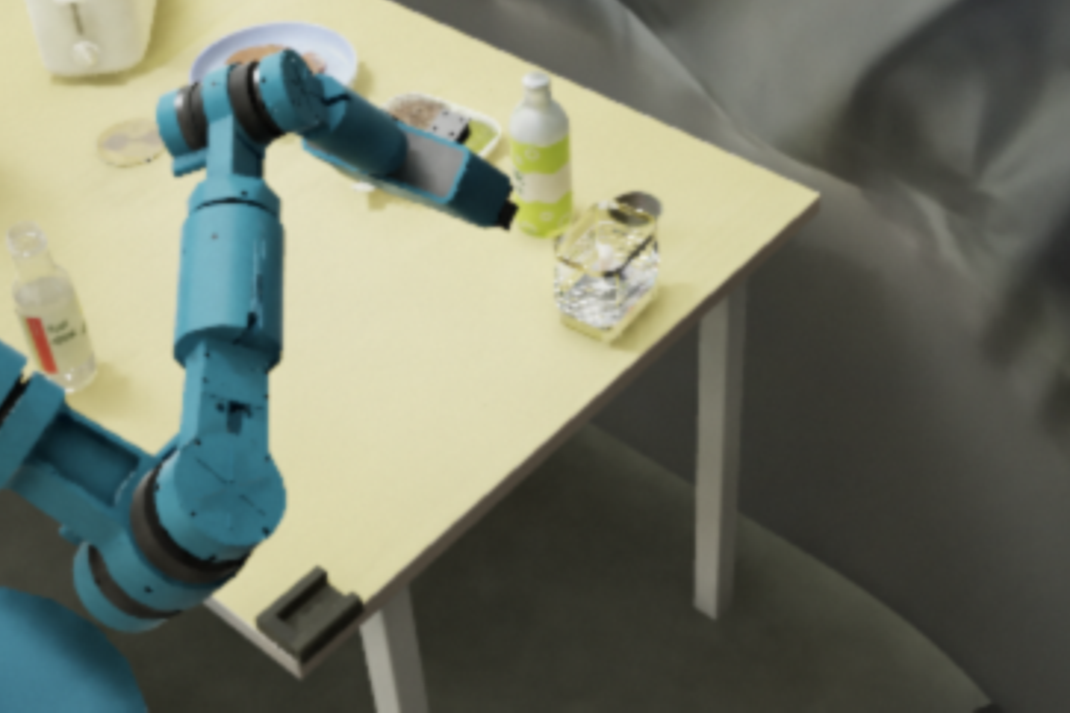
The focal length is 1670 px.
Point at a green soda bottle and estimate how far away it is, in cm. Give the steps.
Pixel: (543, 157)
Edge pixels: (513, 169), (571, 167)
Size in pixels = √((571 - 513)² + (169 - 167)²) = 58 px
Real size ≈ 6.2 cm
Distance = focal length · real size / size in pixels = 1670 · 6.2 / 58 = 178.5 cm
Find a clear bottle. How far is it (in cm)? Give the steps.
Pixel: (48, 287)
Edge pixels: (18, 316), (76, 297)
Size in pixels = √((76 - 18)² + (316 - 297)²) = 61 px
Real size ≈ 5.8 cm
Distance = focal length · real size / size in pixels = 1670 · 5.8 / 61 = 158.8 cm
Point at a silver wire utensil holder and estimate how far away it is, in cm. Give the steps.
Pixel: (573, 313)
Edge pixels: (607, 200), (607, 341)
Size in pixels = 341 - 200 = 141 px
Real size ≈ 14.6 cm
Distance = focal length · real size / size in pixels = 1670 · 14.6 / 141 = 172.9 cm
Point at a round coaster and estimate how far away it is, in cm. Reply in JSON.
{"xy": [134, 137], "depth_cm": 201.6}
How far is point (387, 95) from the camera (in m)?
2.059
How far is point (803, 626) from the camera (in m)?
2.318
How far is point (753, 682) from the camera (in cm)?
225.5
